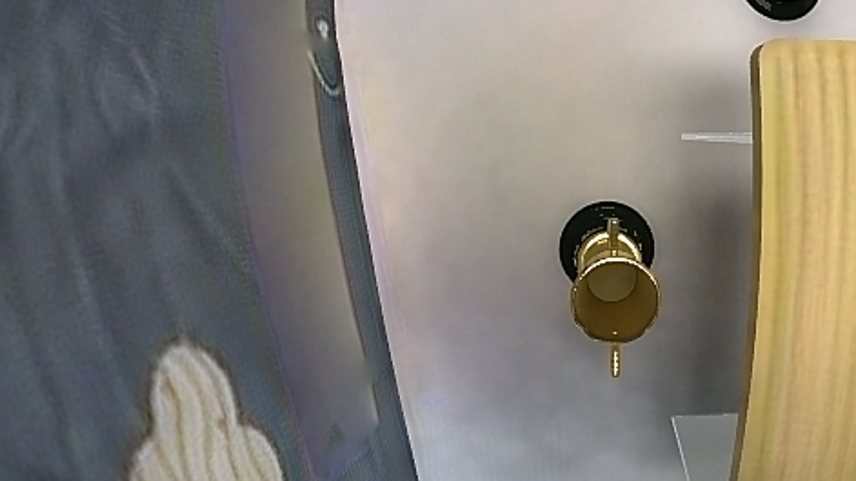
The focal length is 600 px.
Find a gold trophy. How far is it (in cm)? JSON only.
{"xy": [624, 284], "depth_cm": 23.5}
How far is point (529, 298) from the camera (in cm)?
30.0
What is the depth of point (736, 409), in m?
0.284
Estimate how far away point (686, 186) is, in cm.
28.0
